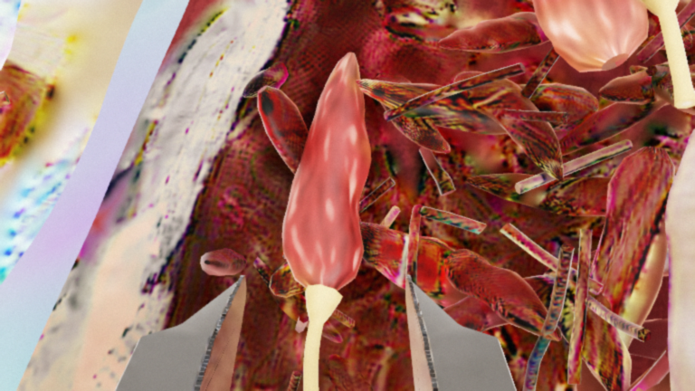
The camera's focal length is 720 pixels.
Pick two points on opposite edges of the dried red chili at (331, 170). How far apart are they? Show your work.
True span ≈ 2.2 cm
Endpoints: (297, 168), (368, 173)
Apparent span = √((368 - 297)² + (173 - 168)²) = 71 px
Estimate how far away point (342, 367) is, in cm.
23.6
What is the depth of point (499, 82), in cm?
22.8
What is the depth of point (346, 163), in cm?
21.3
